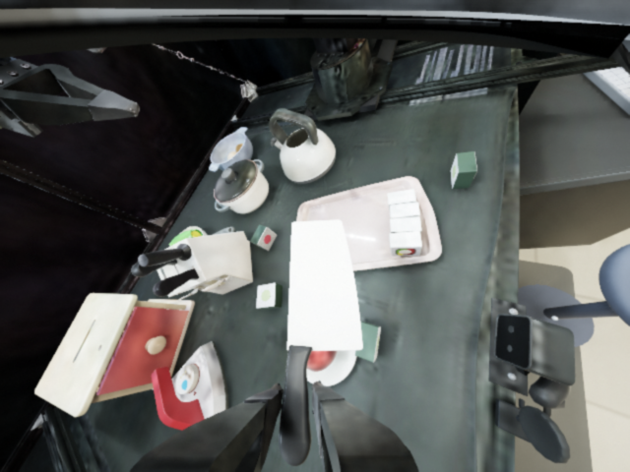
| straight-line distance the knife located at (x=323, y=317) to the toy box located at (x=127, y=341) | 337 millimetres |
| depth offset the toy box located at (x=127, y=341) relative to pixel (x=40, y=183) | -72 millimetres |
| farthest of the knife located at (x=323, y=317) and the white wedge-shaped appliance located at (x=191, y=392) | the white wedge-shaped appliance |
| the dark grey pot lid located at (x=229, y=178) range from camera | 386 millimetres |
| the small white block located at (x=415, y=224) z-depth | 242 millimetres |
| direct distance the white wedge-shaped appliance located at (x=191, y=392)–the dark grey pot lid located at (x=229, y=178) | 374 millimetres |
